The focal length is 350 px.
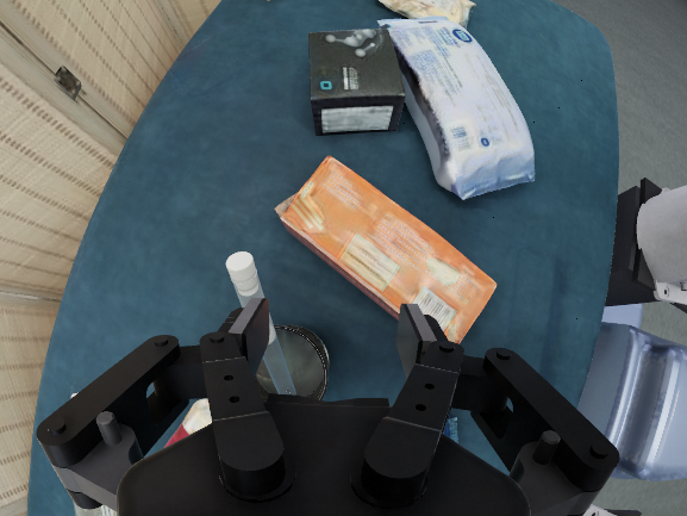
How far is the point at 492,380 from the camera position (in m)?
0.100

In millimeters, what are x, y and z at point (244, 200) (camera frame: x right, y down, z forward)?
(-117, -68, 405)

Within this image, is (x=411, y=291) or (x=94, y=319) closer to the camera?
(x=411, y=291)

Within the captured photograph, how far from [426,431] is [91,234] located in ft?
1.633

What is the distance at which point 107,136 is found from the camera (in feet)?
1.412

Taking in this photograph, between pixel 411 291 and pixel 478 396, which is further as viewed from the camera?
pixel 411 291

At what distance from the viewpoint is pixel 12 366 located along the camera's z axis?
1.562ft

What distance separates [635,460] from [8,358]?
1.132 metres

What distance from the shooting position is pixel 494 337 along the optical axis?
379mm

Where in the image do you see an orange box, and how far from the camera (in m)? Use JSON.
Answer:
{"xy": [349, 222], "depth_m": 0.349}

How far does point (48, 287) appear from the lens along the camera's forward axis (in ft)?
1.971

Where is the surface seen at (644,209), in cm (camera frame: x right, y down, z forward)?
(45.1, -7.2, 39.2)

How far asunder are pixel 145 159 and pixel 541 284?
538 mm

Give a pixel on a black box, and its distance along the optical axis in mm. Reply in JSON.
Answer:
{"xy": [349, 67], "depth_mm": 350}

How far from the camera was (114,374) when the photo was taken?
8.1 cm

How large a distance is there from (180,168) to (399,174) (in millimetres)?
277

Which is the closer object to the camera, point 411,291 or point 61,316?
point 411,291

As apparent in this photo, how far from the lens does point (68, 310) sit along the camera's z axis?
38.0 cm

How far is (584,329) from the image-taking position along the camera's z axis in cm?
38.0
